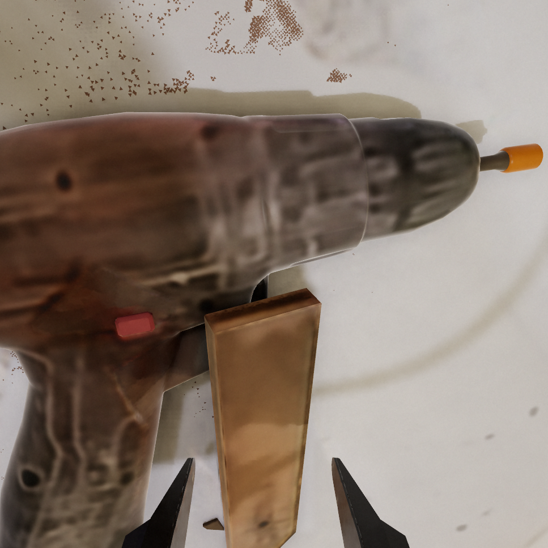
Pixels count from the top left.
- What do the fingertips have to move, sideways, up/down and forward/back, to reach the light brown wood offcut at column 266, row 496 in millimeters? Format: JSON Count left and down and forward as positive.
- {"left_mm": -2, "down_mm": 37, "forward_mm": 20}
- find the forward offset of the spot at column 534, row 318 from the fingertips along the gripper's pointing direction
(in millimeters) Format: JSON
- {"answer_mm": 69}
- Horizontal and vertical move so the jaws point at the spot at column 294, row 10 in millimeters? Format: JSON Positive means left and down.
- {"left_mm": -10, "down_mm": -143}
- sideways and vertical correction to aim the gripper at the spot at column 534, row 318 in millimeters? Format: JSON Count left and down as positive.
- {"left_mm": -131, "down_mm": -20}
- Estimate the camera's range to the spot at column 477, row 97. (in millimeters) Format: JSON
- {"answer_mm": 154}
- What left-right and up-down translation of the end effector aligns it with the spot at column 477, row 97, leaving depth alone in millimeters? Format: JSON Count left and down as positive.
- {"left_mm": -82, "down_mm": -118}
